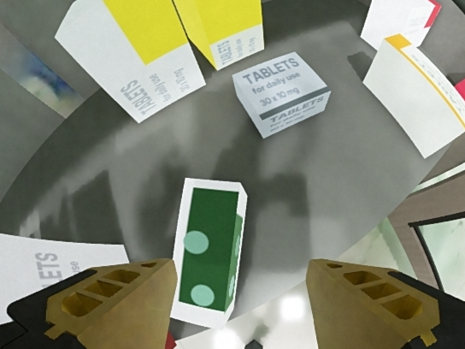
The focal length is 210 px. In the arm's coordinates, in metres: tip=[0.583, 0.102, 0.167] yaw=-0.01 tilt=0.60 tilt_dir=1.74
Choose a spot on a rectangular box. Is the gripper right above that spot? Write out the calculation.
Rectangular box: pixel (208, 275)
Going straight down, the gripper lands at: (252, 254)
Offset right in the image ≈ -0.023 m
Offset up in the image ≈ -0.009 m
Image right, in the arm's axes = (cos(yaw), sin(yaw)) = (cos(-0.01), sin(-0.01)) = (1.000, -0.010)
Image up, in the arm's axes = (-sin(yaw), cos(yaw)) = (0.010, 1.000)
Move = offset right × image right + offset up × image up = -0.023 × (1.000, -0.010) + (-0.009) × (0.010, 1.000) = (-0.023, -0.009) m
Target = tip + move = (0.583, 0.102) + (-0.023, -0.009) = (0.560, 0.093) m
Length of the move = √((-0.023)² + (-0.009)²) = 0.025 m
Lined up (within 0.02 m)? 0.025 ≥ 0.02, so no
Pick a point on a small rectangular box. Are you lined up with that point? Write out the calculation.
Small rectangular box: pixel (285, 87)
Going straight down, the gripper lands at: (252, 254)
Offset right in the image ≈ 0.032 m
Offset up in the image ≈ 0.128 m
Image right, in the arm's axes = (cos(yaw), sin(yaw)) = (cos(-0.01), sin(-0.01)) = (1.000, -0.010)
Image up, in the arm's axes = (-sin(yaw), cos(yaw)) = (0.010, 1.000)
Move = offset right × image right + offset up × image up = 0.032 × (1.000, -0.010) + 0.128 × (0.010, 1.000) = (0.033, 0.128) m
Target = tip + move = (0.583, 0.102) + (0.033, 0.128) = (0.616, 0.230) m
Length of the move = √(0.033² + 0.128²) = 0.132 m
Lined up (within 0.02 m)? 0.132 ≥ 0.02, so no
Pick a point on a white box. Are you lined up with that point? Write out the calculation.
White box: pixel (398, 4)
Going straight down, the gripper lands at: (252, 254)
Offset right in the image ≈ 0.171 m
Offset up in the image ≈ 0.227 m
Image right, in the arm's axes = (cos(yaw), sin(yaw)) = (cos(-0.01), sin(-0.01)) = (1.000, -0.010)
Image up, in the arm's axes = (-sin(yaw), cos(yaw)) = (0.010, 1.000)
Move = offset right × image right + offset up × image up = 0.171 × (1.000, -0.010) + 0.227 × (0.010, 1.000) = (0.173, 0.225) m
Target = tip + move = (0.583, 0.102) + (0.173, 0.225) = (0.756, 0.327) m
Length of the move = √(0.173² + 0.225²) = 0.284 m
Lined up (within 0.02 m)? 0.284 ≥ 0.02, so no
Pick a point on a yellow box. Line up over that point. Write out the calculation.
Yellow box: pixel (211, 7)
Going straight down, the gripper lands at: (252, 254)
Offset right in the image ≈ -0.025 m
Offset up in the image ≈ 0.194 m
Image right, in the arm's axes = (cos(yaw), sin(yaw)) = (cos(-0.01), sin(-0.01)) = (1.000, -0.010)
Image up, in the arm's axes = (-sin(yaw), cos(yaw)) = (0.010, 1.000)
Move = offset right × image right + offset up × image up = -0.025 × (1.000, -0.010) + 0.194 × (0.010, 1.000) = (-0.023, 0.194) m
Target = tip + move = (0.583, 0.102) + (-0.023, 0.194) = (0.560, 0.296) m
Length of the move = √((-0.023)² + 0.194²) = 0.195 m
Lined up already (within 0.02 m)? 0.195 ≥ 0.02, so no
